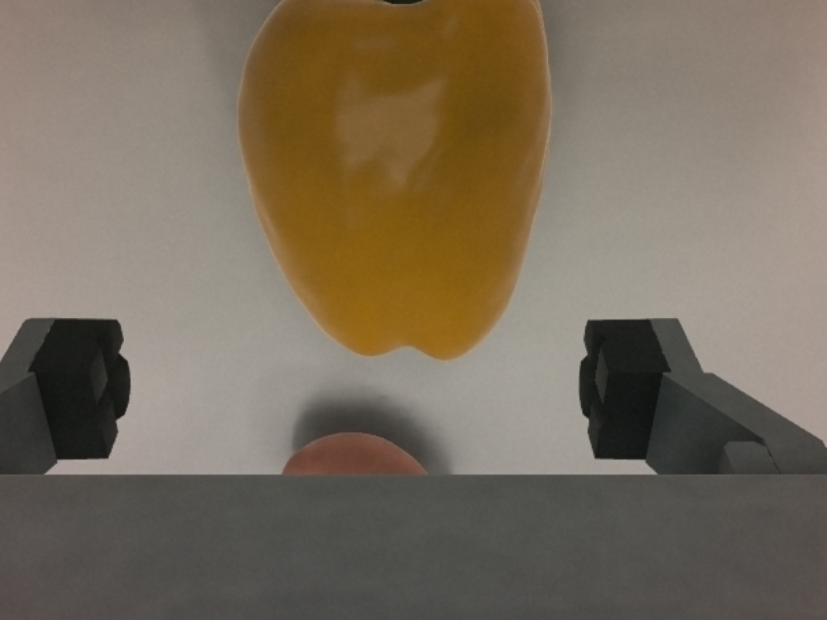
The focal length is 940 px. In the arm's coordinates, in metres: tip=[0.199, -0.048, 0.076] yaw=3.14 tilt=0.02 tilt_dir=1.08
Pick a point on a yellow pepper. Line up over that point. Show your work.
Yellow pepper: at (441, 117)
Going straight down, the gripper lands at: (363, 215)
Error right in the image ~ 0.016 m
Error up in the image ~ 0.022 m
Image right, in the arm's axes = (cos(yaw), sin(yaw)) = (cos(3.14), sin(3.14)) = (-1.000, 0.002)
Image up, in the arm's axes = (-sin(yaw), cos(yaw)) = (-0.002, -1.000)
Move = error right * image right + error up * image up = 0.016 * (-1.000, 0.002) + 0.022 * (-0.002, -1.000) = (-0.016, -0.022) m
New position = tip + move = (0.199, -0.048) + (-0.016, -0.022) = (0.183, -0.070) m
Distance to move = sqrt((-0.016)**2 + (-0.022)**2) = 0.027 m
Lined up to begin with (within 0.02 m)? 0.027 >= 0.02, so no
